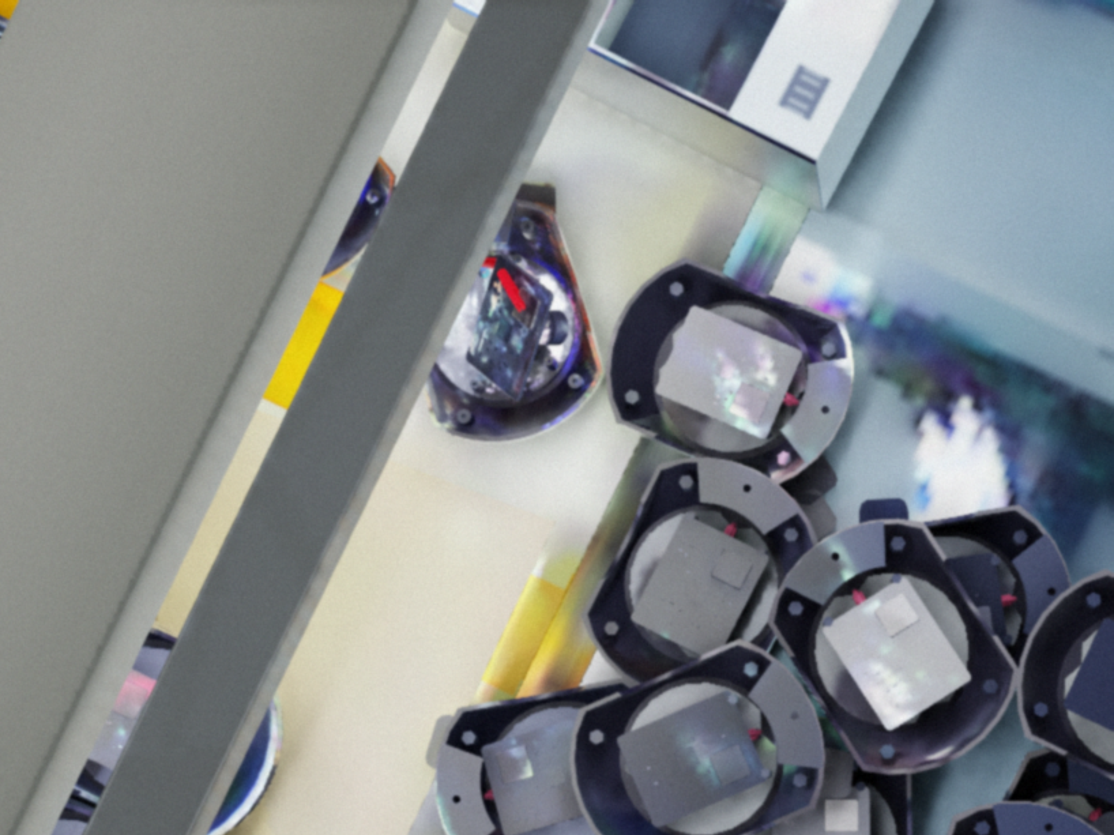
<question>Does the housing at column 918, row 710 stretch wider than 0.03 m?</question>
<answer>yes</answer>
